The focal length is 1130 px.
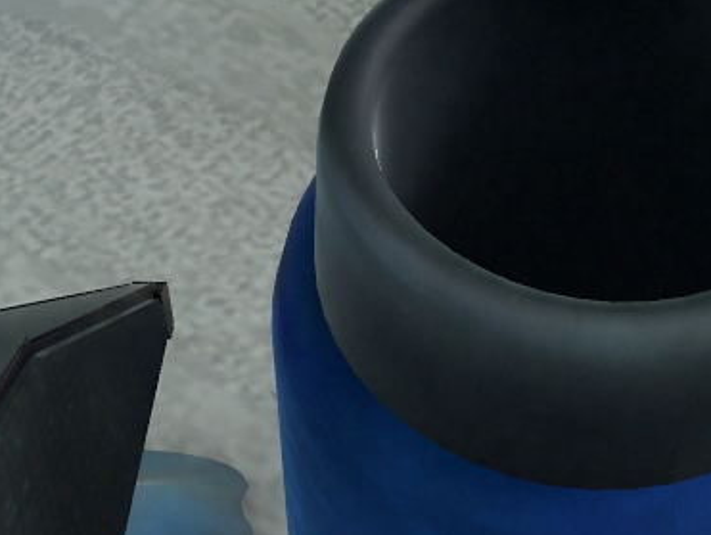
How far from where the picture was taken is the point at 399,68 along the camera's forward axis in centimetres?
7.4

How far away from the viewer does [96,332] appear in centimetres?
9.1

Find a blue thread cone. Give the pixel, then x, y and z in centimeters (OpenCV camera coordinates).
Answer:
(595, 234), at (2.2, -0.3, 10.3)

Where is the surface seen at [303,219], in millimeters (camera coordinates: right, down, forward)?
(-4, -3, 83)

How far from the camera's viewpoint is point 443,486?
70 mm

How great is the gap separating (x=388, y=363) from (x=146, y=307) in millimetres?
41

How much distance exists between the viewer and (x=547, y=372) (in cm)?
6.0

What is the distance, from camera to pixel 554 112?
0.089 metres

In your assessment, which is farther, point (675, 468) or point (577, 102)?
point (577, 102)

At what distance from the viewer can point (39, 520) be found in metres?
0.080

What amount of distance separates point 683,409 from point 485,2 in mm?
32

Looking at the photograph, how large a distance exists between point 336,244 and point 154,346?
1.69 inches

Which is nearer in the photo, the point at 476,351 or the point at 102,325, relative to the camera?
the point at 476,351

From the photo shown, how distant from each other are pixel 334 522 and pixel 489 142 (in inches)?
1.26

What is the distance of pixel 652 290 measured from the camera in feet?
0.346

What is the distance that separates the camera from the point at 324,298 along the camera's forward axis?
0.074 meters

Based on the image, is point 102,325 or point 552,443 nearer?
point 552,443

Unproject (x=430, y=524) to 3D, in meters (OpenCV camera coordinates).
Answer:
(0.005, 0.016, 0.071)
